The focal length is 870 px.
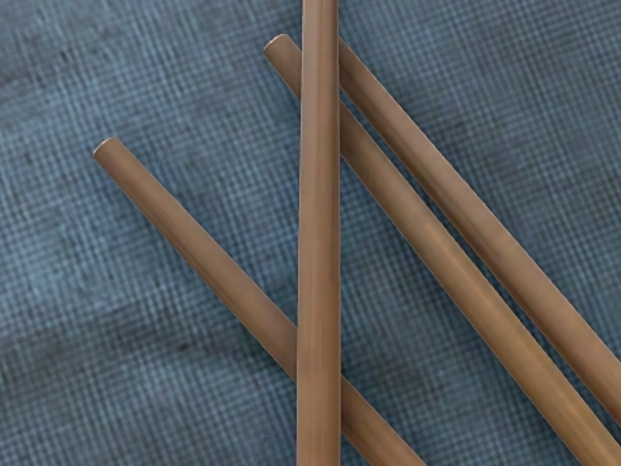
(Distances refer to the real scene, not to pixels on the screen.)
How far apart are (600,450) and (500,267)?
3.2cm

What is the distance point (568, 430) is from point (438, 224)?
3.8 centimetres

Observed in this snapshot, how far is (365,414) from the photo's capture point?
13.7 cm

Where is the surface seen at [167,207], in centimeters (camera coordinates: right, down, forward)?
(-2.3, -0.4, 13.8)

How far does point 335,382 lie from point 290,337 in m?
0.011

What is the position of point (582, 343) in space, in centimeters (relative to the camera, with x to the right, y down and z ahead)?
(4.3, 1.8, 14.2)

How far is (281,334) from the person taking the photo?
0.449ft

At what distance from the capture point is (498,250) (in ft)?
0.466

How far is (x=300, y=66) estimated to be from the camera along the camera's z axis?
143 mm

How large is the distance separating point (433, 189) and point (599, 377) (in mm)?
40

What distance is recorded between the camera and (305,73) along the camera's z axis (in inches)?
5.32

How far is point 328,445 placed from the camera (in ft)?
0.426

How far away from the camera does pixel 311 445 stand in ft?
0.425

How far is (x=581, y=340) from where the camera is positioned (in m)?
0.142

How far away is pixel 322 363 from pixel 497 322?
3.0 centimetres

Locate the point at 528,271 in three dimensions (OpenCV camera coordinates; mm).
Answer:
(35, 6, 142)

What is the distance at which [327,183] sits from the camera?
13.3cm
